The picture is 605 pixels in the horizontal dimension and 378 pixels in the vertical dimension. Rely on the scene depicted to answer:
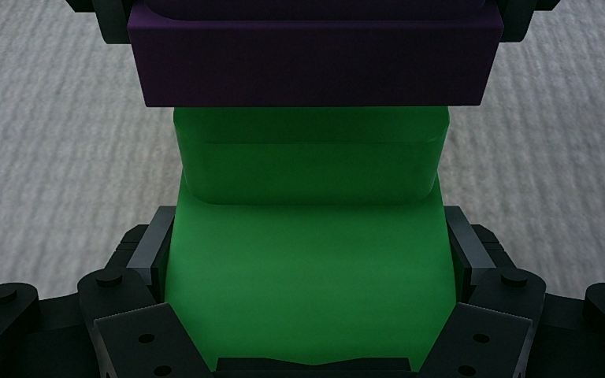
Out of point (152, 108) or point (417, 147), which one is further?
point (152, 108)

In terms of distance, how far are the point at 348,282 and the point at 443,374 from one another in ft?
0.166

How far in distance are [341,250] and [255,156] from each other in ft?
0.093

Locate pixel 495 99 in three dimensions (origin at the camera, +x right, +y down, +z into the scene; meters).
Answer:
(0.087, -0.040, 0.294)

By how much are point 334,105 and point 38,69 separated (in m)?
0.226

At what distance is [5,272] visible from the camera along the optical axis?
0.234 m

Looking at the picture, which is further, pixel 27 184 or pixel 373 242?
pixel 27 184

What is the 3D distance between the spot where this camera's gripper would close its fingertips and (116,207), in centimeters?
11.1

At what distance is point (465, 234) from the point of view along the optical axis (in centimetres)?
14.8

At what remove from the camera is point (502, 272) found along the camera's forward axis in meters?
0.126

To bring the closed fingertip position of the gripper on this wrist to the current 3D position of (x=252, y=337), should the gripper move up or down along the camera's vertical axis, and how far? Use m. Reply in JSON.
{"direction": "down", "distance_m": 0.018}

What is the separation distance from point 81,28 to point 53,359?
23.8cm

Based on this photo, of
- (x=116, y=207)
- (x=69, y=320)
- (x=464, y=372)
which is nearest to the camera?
(x=464, y=372)

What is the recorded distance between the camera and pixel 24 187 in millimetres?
259

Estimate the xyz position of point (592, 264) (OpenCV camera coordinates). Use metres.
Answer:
(0.107, 0.028, 0.238)

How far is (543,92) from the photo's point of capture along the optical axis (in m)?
0.297

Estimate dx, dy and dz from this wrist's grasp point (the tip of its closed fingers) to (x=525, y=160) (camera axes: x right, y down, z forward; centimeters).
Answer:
(9.1, -2.6, 10.0)

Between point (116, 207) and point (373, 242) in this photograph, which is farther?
point (116, 207)

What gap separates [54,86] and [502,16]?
23.5 cm

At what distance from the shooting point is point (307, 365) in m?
0.104

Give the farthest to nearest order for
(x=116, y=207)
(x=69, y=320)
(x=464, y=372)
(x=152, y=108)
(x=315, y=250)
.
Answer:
(x=152, y=108)
(x=116, y=207)
(x=315, y=250)
(x=69, y=320)
(x=464, y=372)

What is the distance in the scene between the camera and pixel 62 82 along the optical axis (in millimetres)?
298

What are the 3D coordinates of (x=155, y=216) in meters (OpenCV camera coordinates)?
(-0.036, 0.007, 0.158)

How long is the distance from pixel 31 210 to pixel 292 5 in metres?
0.183

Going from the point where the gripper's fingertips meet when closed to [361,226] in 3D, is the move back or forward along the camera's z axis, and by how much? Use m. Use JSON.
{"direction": "back", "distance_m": 0.022}

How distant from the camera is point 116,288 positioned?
0.123 meters

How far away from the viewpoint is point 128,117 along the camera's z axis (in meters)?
0.285
